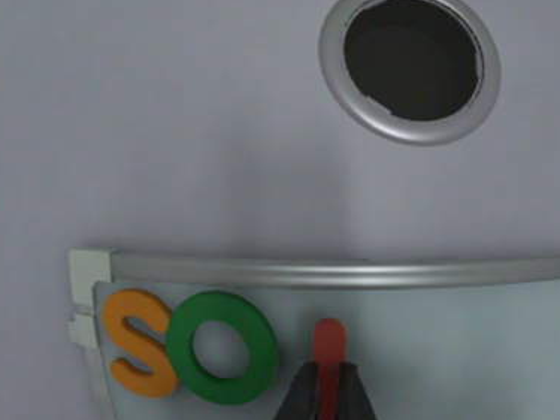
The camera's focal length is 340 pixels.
[request] How far off is pixel (x=112, y=325) from whoever took this picture (cm)?
[reply] Roughly 11 cm.
[request] Find the depth of pixel (x=136, y=340). Report lengths in cm.
[reply] Roughly 11 cm.
[request] Checking: how far is pixel (x=541, y=292) from my camera right now (cm)?
[reply] Roughly 9 cm.
[request] Please determine how far apart pixel (x=136, y=340) and pixel (x=112, y=325) are. Report lengths in cm.
[reply] Roughly 1 cm.
